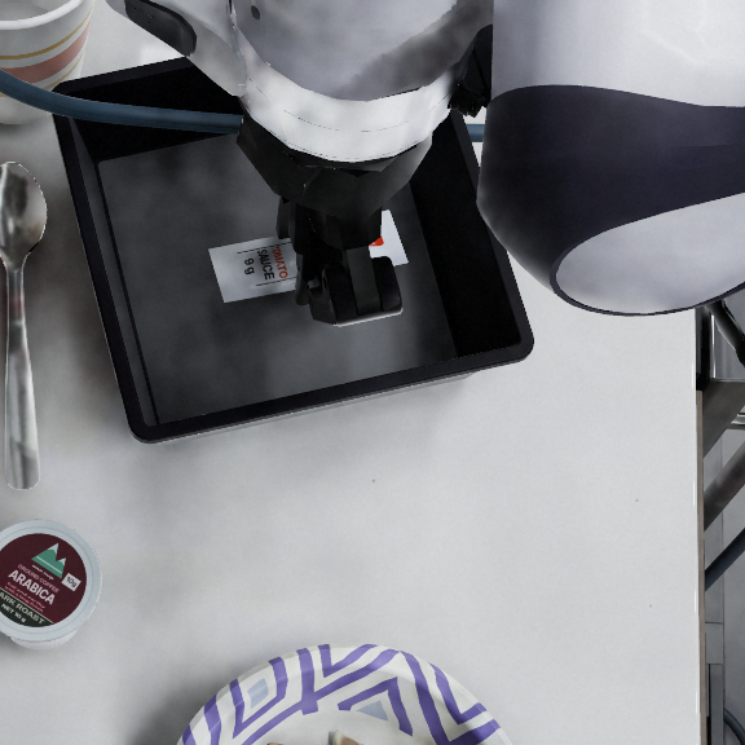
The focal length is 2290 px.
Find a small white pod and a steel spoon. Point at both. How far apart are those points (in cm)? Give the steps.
Small white pod: pixel (42, 589), depth ≈ 91.0 cm
Steel spoon: pixel (5, 223), depth ≈ 101.1 cm
Offset in the image plane ≈ 15.5 cm
Depth offset = 101.1 − 91.0 = 10.1 cm
Straight-line distance = √(offset in the image plane² + depth offset²) = √(15.5² + 10.1²) = 18.5 cm
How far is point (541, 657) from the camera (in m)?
0.964
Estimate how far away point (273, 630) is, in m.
0.958
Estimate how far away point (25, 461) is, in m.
0.972
